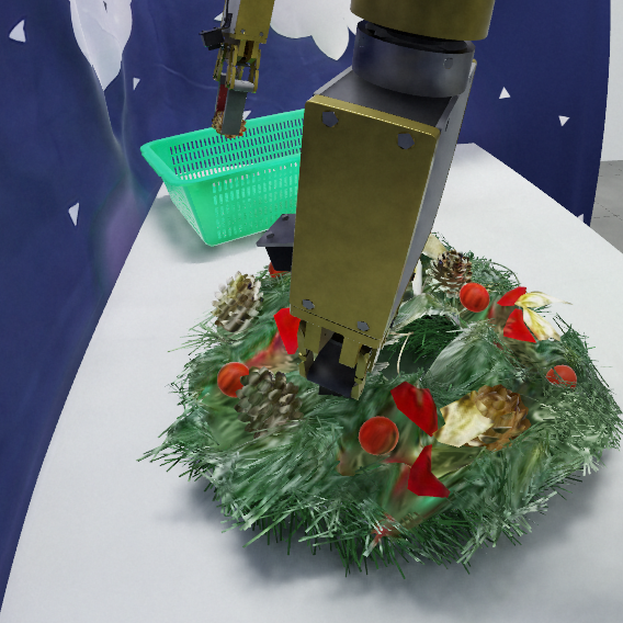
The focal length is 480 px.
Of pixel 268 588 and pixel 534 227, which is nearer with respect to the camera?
pixel 268 588

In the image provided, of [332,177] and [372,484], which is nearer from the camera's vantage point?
[332,177]

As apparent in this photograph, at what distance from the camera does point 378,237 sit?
0.151 m

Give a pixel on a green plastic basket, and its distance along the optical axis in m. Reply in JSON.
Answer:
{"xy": [196, 192], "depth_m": 0.539}

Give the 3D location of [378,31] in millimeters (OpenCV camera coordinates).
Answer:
(25, -101, 153)

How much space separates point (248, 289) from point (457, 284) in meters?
0.167

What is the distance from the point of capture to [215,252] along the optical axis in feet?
1.952

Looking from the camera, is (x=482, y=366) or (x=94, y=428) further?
(x=94, y=428)

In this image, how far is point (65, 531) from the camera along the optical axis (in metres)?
0.276

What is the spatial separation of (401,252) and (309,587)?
0.207 m

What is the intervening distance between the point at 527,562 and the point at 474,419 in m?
0.100

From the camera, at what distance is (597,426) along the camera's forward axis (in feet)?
0.825

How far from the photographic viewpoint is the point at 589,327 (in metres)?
0.414

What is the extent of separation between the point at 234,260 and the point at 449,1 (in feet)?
1.583

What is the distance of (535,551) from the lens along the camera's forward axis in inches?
9.79

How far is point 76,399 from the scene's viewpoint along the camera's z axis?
38.3 cm

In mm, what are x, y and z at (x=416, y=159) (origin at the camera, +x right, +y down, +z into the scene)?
(29, -42, 127)

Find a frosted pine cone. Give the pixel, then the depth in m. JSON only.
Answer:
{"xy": [236, 297], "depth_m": 0.346}

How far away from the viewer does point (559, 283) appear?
1.574ft
